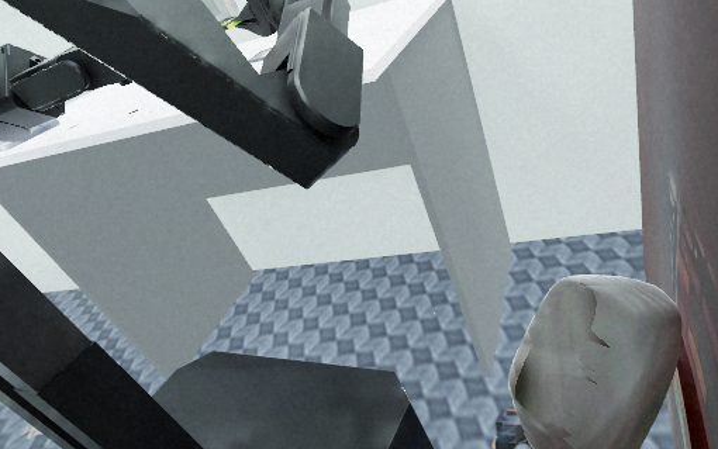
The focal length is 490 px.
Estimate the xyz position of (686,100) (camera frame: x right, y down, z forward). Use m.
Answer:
(0.303, -0.113, 0.410)

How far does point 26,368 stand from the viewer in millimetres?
614

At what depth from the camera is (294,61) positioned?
534 millimetres

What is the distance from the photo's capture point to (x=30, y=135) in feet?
3.43

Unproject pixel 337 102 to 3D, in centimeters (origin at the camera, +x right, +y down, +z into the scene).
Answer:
(-1.2, -12.2, 53.1)

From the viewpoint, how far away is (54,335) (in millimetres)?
638

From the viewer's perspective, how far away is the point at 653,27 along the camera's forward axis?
599mm

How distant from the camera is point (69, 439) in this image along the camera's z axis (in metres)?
0.73

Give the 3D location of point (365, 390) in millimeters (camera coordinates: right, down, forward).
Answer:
(24, 310, 889)

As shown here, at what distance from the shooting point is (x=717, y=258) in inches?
13.09

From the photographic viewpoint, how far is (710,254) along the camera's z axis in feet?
1.17

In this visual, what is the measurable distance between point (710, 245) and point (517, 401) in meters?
0.23

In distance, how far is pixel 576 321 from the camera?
0.824ft
